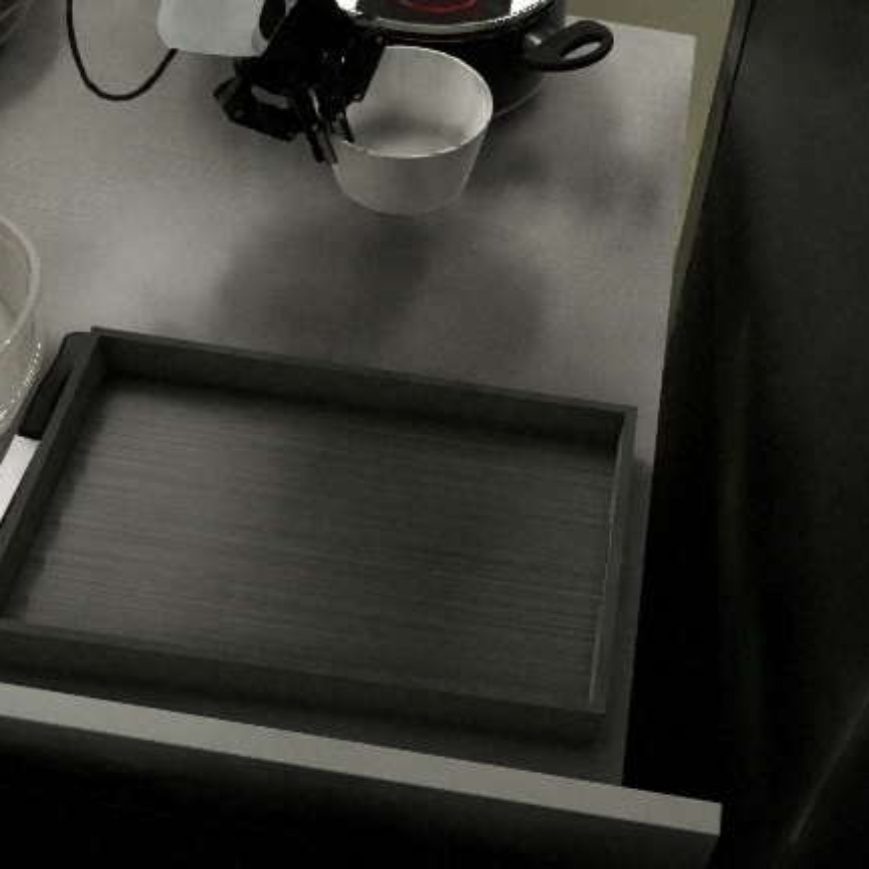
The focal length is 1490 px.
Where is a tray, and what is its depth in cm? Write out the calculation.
Position in the image: (95, 560)
Opposite edges: (18, 491), (619, 572)
Span in the image = sqrt((619 - 18)**2 + (572 - 491)**2) = 606 px
Real span ~ 38.4 cm
Distance from the camera = focal length * real span / span in the image = 1490 * 38.4 / 606 = 94.4 cm
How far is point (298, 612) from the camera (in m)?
0.93
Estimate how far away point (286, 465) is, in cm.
100.3
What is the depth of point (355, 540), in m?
0.97
